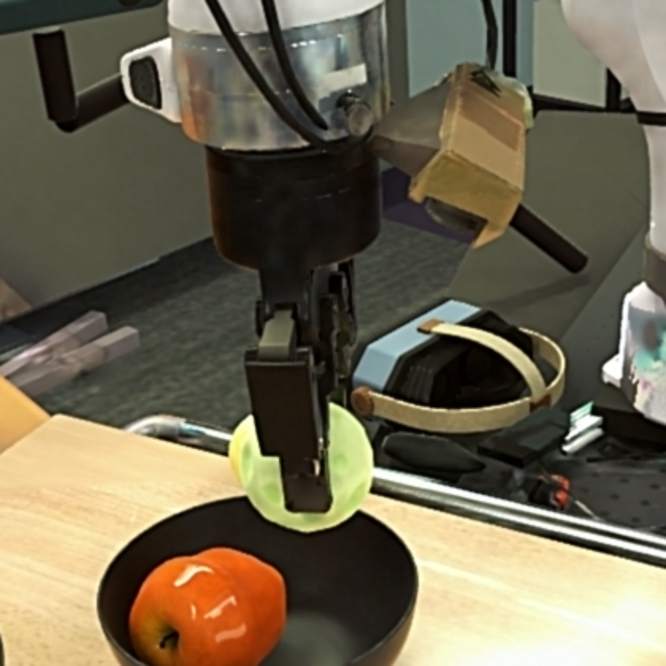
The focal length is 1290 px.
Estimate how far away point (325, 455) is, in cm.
59.2
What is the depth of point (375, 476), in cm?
91.6
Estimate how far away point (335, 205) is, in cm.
52.9
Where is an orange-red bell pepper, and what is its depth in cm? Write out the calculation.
Location: (205, 638)
Edges: (139, 592), (278, 638)
Size in pixels = √((278 - 139)² + (638 - 592)²) = 146 px
True size ≈ 8.0 cm
Distance = focal length · true size / size in pixels = 1290 · 8.0 / 146 = 70.7 cm
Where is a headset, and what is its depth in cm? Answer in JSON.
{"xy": [449, 343], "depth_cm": 118.1}
